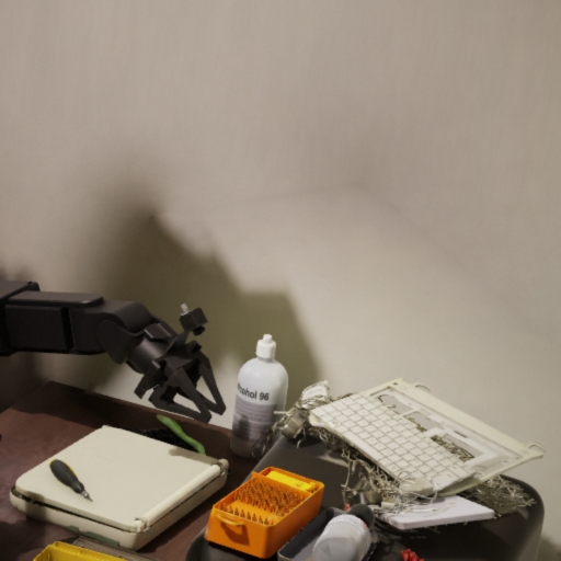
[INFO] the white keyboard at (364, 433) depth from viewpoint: 2.8 meters
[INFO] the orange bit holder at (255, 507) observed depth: 2.6 meters
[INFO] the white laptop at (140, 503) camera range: 2.8 meters
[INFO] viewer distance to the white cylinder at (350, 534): 2.5 meters
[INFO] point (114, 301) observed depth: 2.9 meters
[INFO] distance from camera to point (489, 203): 3.0 meters
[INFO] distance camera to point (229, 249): 3.1 meters
